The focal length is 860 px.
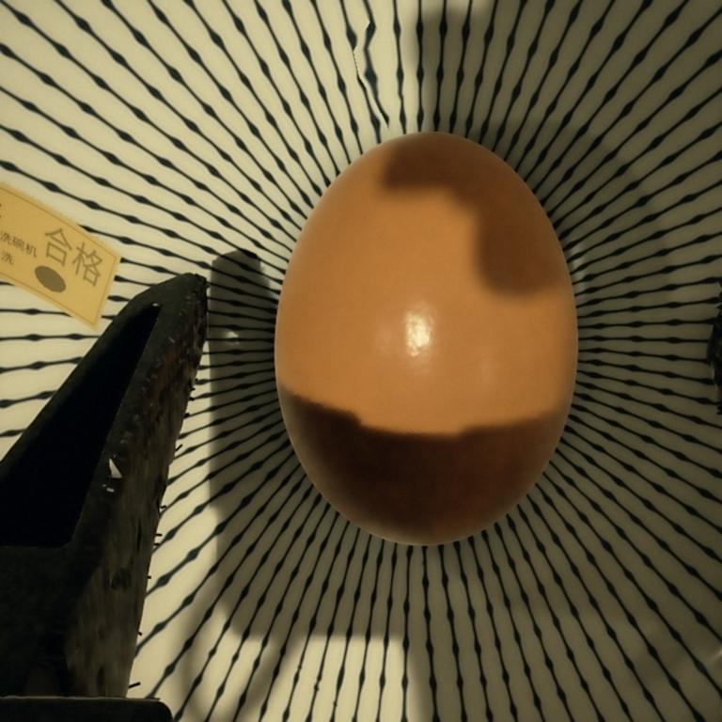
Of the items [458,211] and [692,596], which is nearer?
[458,211]

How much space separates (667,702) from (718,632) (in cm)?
1.5

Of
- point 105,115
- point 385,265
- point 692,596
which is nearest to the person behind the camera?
point 385,265

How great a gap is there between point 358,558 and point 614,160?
0.08m

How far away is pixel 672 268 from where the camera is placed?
140 mm

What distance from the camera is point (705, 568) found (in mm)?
151

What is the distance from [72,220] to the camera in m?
0.14

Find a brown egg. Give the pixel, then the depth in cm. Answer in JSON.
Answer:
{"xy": [377, 291], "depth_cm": 10.1}

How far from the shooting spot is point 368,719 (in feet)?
0.52

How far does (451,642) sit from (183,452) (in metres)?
0.06

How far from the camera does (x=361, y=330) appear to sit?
0.10 metres

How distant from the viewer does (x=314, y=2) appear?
0.13m

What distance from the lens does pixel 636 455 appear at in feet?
0.49

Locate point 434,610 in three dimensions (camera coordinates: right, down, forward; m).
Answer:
(0.013, 0.045, 0.157)

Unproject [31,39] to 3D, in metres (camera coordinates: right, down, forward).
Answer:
(-0.047, -0.046, 0.124)

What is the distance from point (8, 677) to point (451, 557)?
0.10m

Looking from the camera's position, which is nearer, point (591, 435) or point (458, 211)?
point (458, 211)

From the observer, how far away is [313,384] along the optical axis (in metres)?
0.11
